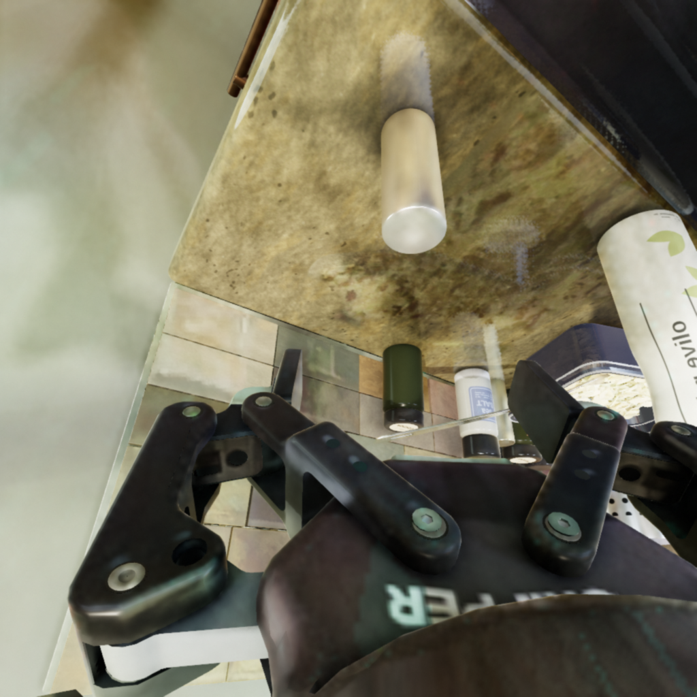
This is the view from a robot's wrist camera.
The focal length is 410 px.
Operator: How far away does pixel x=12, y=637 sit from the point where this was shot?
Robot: 239 mm
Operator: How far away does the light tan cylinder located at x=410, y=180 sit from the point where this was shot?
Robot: 194 mm
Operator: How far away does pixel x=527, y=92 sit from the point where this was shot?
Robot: 216 mm
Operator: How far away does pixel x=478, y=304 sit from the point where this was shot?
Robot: 383 mm
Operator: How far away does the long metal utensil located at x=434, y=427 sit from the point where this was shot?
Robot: 366 mm
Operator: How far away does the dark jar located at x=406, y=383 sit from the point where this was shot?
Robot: 424 mm
